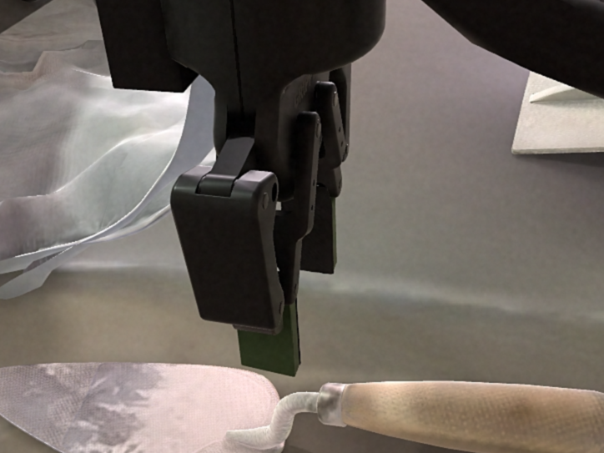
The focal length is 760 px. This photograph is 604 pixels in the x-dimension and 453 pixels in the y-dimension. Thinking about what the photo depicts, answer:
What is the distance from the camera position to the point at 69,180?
0.537 meters

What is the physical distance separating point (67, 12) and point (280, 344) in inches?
28.31

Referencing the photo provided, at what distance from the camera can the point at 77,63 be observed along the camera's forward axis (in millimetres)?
723

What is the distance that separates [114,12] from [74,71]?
0.452 metres

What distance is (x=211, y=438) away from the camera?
387 millimetres

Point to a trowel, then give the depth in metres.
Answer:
(193, 432), 0.390 metres

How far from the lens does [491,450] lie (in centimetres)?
32.2

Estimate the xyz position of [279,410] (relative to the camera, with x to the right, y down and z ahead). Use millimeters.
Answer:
(-11, 88, 363)

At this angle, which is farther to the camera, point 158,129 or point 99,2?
point 158,129

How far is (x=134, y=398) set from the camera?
1.345 ft

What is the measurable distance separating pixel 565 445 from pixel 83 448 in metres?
0.232

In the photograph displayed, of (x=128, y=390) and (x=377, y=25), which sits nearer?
(x=377, y=25)

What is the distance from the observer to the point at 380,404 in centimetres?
33.8

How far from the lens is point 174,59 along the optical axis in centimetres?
24.5

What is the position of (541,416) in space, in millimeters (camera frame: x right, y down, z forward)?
(99, 78, 313)

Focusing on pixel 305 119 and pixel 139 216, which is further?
pixel 139 216

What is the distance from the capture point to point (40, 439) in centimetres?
38.7

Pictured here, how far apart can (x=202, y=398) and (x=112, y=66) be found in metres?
0.214
